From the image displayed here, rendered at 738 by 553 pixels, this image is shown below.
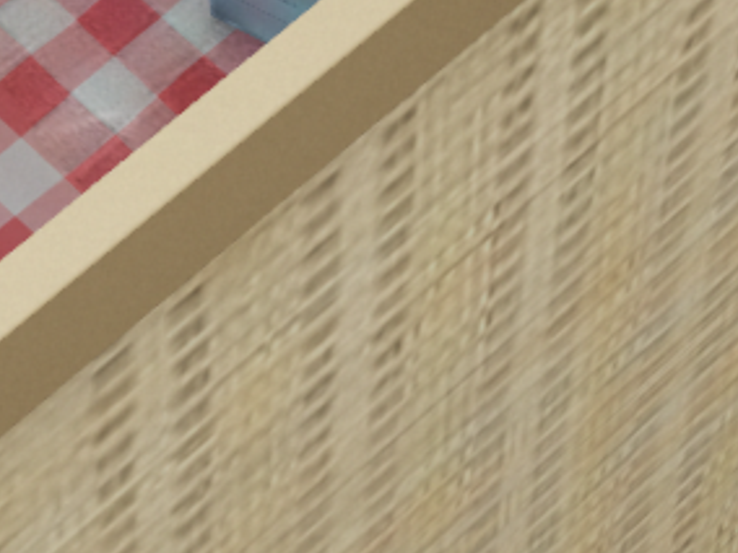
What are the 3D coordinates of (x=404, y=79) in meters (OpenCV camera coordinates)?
(0.007, -0.040, 0.958)

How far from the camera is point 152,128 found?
2.151 meters

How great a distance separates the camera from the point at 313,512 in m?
1.103

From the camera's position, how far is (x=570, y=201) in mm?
1099

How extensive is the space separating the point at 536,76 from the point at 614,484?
0.787ft

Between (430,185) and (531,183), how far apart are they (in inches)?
1.93

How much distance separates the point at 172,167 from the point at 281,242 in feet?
0.259

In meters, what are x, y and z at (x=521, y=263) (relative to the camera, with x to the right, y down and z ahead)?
(0.035, -0.003, 1.101)

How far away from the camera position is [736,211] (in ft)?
3.900

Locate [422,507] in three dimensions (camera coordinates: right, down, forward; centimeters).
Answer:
(1.3, 5.6, 115.5)

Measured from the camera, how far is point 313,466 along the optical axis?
1.085 metres

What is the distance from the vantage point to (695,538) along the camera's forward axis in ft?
4.385

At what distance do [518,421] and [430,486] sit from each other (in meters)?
0.032

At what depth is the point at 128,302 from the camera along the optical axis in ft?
3.045

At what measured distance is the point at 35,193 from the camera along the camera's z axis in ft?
6.996

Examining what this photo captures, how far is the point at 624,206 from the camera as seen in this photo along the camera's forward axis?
112.8 centimetres

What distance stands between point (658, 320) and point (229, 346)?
0.217 meters
